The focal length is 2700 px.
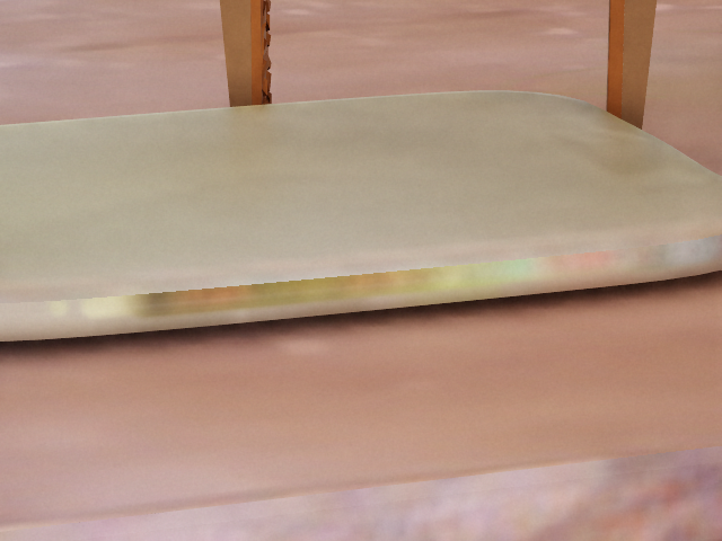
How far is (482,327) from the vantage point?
1.500 feet

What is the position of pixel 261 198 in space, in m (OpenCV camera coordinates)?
(-0.018, -0.013, 0.486)

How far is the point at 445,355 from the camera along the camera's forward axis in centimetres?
44.3

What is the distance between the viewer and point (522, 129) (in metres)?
0.537

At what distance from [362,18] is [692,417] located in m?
0.295

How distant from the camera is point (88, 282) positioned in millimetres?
445

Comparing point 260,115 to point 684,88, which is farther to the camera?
point 684,88

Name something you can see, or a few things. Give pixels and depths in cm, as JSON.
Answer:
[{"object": "frosted box lid", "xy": [485, 192], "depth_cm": 49.1}]

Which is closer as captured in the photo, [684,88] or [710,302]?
[710,302]

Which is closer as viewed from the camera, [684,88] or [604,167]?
[604,167]

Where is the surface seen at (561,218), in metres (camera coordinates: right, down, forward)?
(0.035, -0.009, 0.478)

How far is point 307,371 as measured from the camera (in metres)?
0.436

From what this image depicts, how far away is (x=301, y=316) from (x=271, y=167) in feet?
0.200

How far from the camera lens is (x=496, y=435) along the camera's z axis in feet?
1.340

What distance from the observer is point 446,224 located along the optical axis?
47.3cm

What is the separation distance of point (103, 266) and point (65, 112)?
0.154 metres

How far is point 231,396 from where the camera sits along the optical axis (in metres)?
0.425

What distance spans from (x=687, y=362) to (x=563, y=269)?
0.113ft
